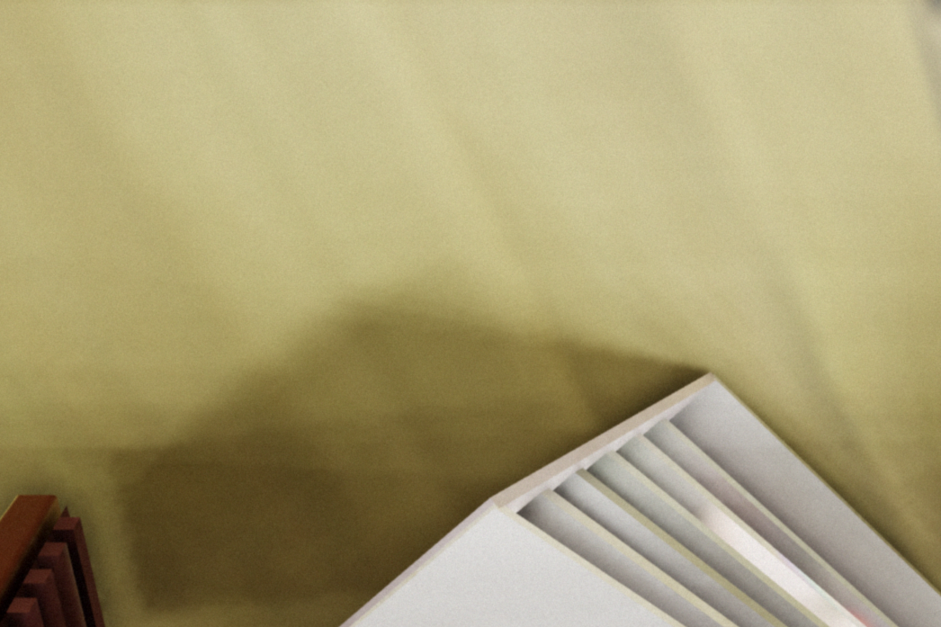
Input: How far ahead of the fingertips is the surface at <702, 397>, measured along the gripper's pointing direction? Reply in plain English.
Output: For the fingertips to be even with the surface at <702, 397>, the arm must advance 0.7 centimetres.
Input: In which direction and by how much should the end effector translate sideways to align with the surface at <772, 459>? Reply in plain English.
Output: I need to move sideways to line up with the surface at <772, 459>, and the move is 2.3 centimetres right.
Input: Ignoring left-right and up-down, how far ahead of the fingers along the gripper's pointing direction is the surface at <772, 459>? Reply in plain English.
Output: To be level with the surface at <772, 459>, the gripper must still advance 0.7 centimetres.
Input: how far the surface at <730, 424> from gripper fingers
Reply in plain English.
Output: The gap from the gripper tips to the surface at <730, 424> is around 2.5 centimetres.
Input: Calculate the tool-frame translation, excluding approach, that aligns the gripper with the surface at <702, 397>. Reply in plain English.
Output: The alignment correction needed for the surface at <702, 397> in the gripper frame is 1.5 centimetres right and 1.9 centimetres up.
